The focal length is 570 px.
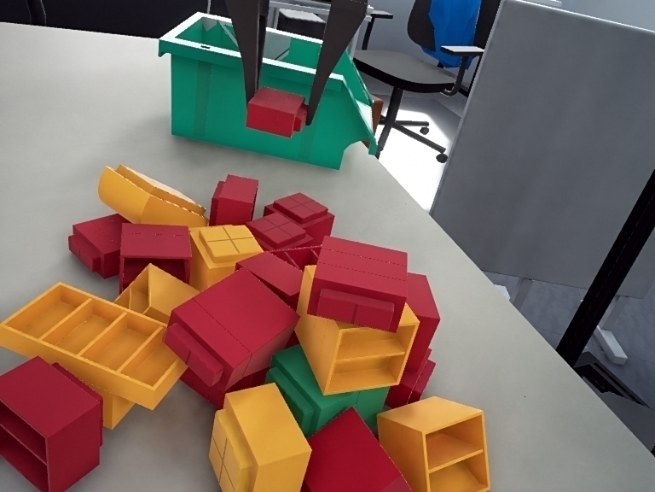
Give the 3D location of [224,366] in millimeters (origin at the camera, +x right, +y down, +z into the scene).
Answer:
(-36, 42, 199)

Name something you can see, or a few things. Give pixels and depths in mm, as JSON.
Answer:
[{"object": "red block", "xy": [278, 111], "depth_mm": 340}, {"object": "yellow block", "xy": [247, 453], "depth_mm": 188}]

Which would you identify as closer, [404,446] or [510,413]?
[404,446]

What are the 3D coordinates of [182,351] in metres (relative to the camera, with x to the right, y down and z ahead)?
(-0.051, 0.037, 0.203)

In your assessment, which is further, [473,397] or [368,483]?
[473,397]

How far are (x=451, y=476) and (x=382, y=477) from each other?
1.99 inches

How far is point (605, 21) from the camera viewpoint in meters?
1.29

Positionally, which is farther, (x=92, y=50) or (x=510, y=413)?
(x=92, y=50)

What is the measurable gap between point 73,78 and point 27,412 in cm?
42.6

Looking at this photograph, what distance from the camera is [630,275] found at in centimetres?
164.4

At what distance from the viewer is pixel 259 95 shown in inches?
13.93

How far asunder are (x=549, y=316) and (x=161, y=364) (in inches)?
70.10

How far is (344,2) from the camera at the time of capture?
31.1cm

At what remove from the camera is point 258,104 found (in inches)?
13.46

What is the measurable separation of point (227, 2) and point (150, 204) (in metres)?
0.12

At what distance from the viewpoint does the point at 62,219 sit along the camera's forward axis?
331 millimetres

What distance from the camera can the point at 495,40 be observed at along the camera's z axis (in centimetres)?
130.4

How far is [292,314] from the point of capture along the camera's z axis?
224 mm
